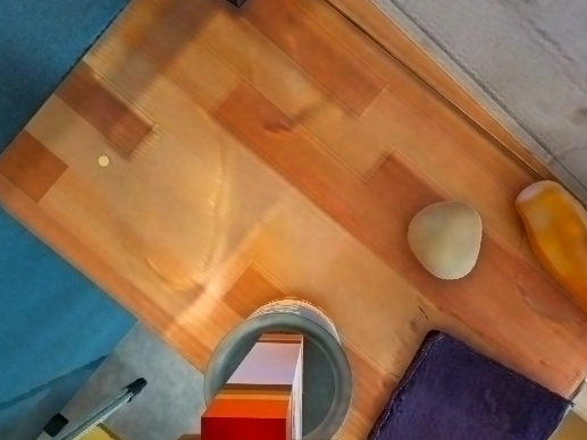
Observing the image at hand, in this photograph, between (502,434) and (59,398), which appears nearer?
(502,434)

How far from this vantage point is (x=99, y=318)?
0.587m

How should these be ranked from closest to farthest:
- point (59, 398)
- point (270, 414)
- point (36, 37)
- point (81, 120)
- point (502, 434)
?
point (270, 414)
point (502, 434)
point (36, 37)
point (81, 120)
point (59, 398)

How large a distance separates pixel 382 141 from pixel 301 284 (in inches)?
4.34

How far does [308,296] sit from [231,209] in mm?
78

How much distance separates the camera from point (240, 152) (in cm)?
24.4

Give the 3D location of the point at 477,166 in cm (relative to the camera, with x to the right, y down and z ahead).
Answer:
(12.5, -3.5, 23.4)

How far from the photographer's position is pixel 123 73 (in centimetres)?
25.5

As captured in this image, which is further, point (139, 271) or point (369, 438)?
point (139, 271)

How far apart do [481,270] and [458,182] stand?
0.203ft

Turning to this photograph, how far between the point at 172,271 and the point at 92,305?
379 mm

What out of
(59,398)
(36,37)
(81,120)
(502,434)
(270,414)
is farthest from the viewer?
(59,398)

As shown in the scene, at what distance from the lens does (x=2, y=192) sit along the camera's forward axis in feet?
0.822

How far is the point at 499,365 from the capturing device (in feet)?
0.678

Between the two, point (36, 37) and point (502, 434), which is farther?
point (36, 37)

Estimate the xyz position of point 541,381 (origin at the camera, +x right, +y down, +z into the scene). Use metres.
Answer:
(0.169, 0.110, 0.214)

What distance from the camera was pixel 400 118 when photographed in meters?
0.241

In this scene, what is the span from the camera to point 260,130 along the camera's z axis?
24.5 centimetres

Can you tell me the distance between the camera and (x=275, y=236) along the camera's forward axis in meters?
0.236

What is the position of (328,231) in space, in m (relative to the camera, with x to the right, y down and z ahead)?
(0.025, 0.009, 0.235)

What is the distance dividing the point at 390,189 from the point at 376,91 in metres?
0.067

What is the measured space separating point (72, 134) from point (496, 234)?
0.291 m

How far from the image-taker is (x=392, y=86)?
0.243 metres
